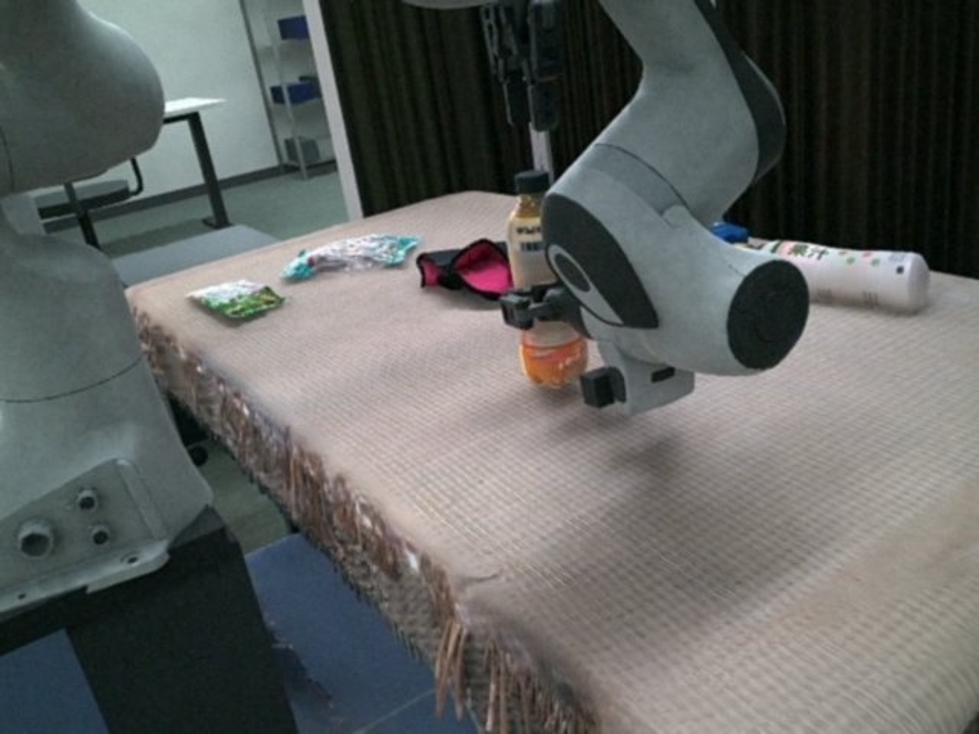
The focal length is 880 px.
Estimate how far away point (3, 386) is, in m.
0.64
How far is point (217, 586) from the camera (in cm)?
72.7
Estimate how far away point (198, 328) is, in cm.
125.5
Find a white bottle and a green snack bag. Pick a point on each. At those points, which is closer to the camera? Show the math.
White bottle: pixel (819, 265), depth ≈ 97.8 cm
Green snack bag: pixel (247, 298), depth ≈ 127.7 cm
Depths: 97.8 < 127.7
Closer: white bottle
